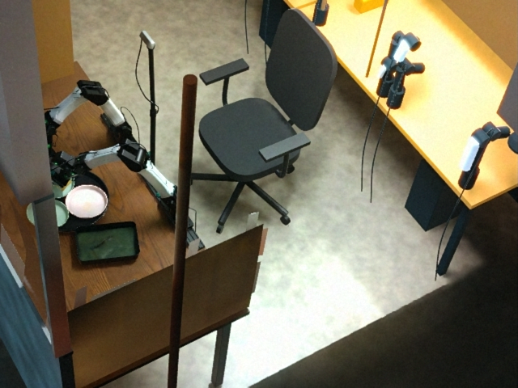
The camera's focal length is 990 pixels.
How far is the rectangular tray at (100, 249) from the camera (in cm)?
431.7
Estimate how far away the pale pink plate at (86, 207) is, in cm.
476.3
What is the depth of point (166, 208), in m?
4.436
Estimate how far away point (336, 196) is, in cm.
557.9
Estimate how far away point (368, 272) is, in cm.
528.2
